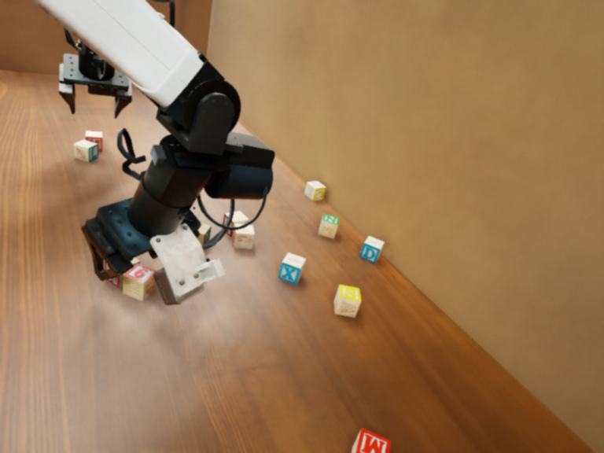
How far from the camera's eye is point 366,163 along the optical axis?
79.2 cm

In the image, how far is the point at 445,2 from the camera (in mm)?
623

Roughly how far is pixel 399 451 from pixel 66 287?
42.7 centimetres

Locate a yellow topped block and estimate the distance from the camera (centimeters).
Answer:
(346,307), 59.5 centimeters

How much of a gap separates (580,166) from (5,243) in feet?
2.36

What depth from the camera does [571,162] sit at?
498 mm

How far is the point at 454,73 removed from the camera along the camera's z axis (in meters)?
0.62

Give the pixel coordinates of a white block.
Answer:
[318,189]

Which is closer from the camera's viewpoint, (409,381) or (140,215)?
(140,215)

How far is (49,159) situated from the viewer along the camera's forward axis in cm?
79.5

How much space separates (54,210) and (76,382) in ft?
1.10

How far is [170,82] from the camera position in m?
0.35

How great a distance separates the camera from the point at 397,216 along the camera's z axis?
73.6 centimetres

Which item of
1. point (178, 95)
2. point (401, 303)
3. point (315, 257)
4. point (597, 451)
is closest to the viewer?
point (178, 95)

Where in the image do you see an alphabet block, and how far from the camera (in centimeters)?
(294, 270), 62.9 centimeters

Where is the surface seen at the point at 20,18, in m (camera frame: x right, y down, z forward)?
(-0.724, -0.534, 1.114)

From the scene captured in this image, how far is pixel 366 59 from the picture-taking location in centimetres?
76.9

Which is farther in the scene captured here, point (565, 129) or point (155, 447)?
point (565, 129)

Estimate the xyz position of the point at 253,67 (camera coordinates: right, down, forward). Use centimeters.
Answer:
(-12.6, -41.4, 112.7)

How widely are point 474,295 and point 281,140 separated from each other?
1.946 feet
